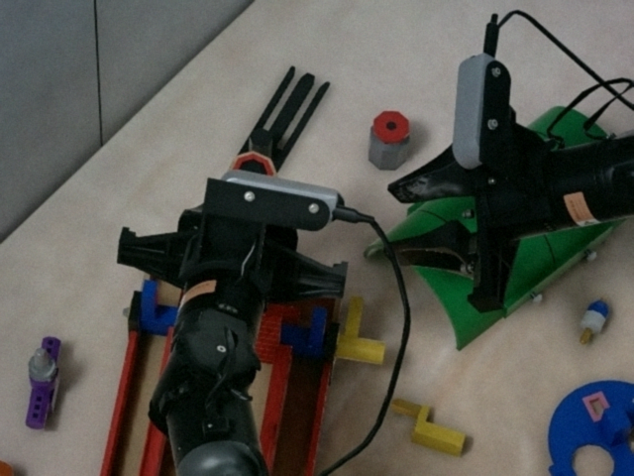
Could you tell me how far apart the surface at 158,65 and the yellow angular block located at 425,430 really are? I need it in meters.
Answer:
0.38 metres
how far away is the white blue barrel located at 596,308 from the camera in this shot
I need it in meters.
Answer:
2.01 metres
Between the black three-pronged bracket located at 266,148 and the white blue barrel located at 596,308, what's the distance? I need it in meters.
Answer:
0.29 metres
Tell me the distance from the viewpoint to the surface at 436,455. I need it in meters.
Answer:
1.96 metres
Estimate the distance between the camera and the black three-pronged bracket located at 266,148. I need it in meters.
Answer:
2.04 metres
4 metres: is the yellow angular block located at 425,430 farther than that from the camera? (Y/N)
Answer:
N
If I'm looking through this camera, how far away is the purple bar located at 48,383? I need it in meters.
Answer:
1.93 metres
